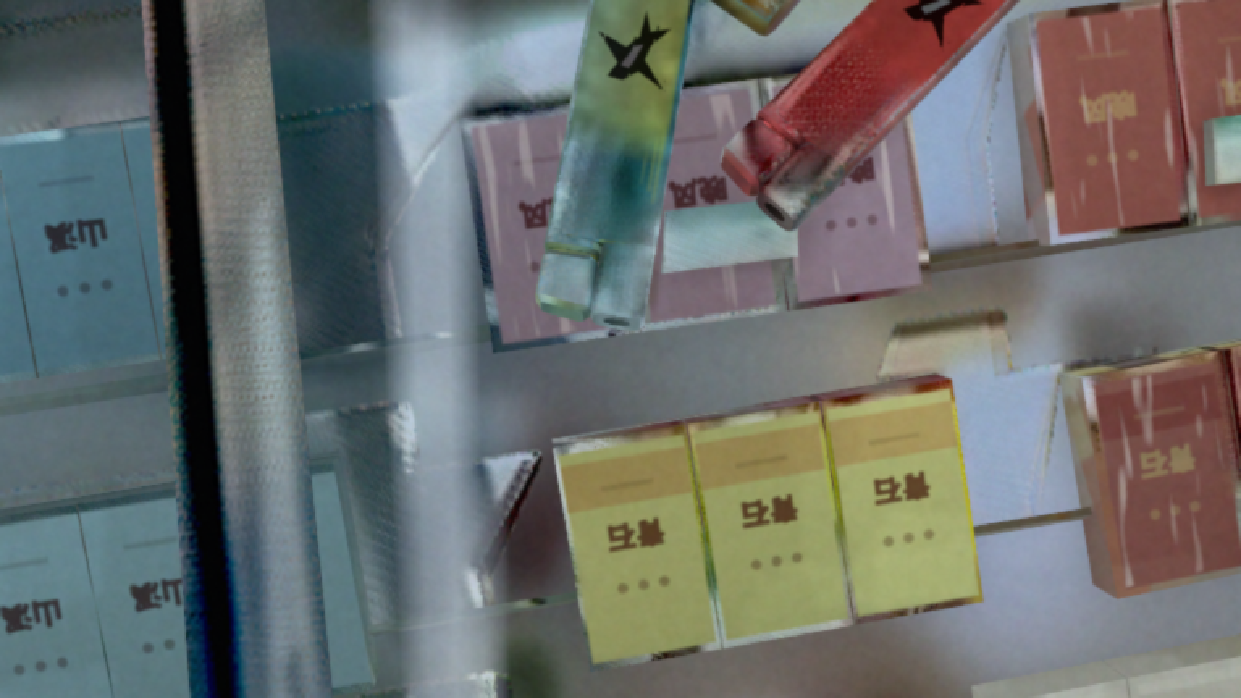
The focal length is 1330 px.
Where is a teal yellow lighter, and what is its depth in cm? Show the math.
Location: (595, 160)
Endpoints: (562, 149), (668, 166)
Size in the image = √((668 - 562)² + (166 - 149)²) = 107 px
True size ≈ 2.3 cm
Distance = focal length × true size / size in the image = 1330 × 2.3 / 107 = 28.6 cm
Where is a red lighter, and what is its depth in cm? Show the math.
Location: (863, 102)
Endpoints: (828, 43), (904, 119)
Size in the image = √((904 - 828)² + (119 - 43)²) = 107 px
True size ≈ 2.3 cm
Distance = focal length × true size / size in the image = 1330 × 2.3 / 107 = 28.6 cm
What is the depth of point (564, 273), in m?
0.274
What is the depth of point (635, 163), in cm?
28.0
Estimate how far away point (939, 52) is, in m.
0.288
